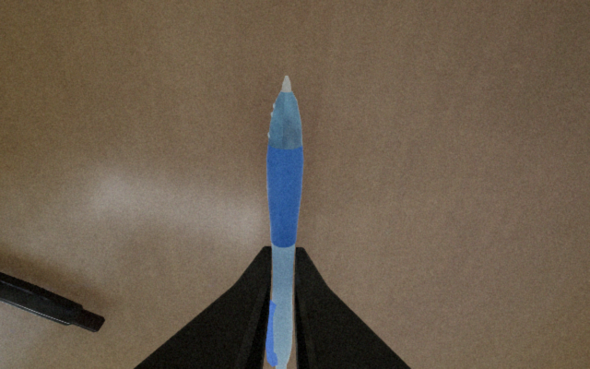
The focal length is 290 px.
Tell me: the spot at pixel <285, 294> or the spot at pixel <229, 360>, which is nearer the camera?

spot at pixel <229, 360>

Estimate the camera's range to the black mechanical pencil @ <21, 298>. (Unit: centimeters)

14

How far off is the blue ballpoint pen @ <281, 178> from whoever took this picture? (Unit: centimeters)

9

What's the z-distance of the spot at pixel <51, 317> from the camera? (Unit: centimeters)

14

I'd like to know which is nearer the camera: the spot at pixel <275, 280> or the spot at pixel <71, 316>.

spot at pixel <275, 280>

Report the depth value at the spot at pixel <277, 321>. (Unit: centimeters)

12

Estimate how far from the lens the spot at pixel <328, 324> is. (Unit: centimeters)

6

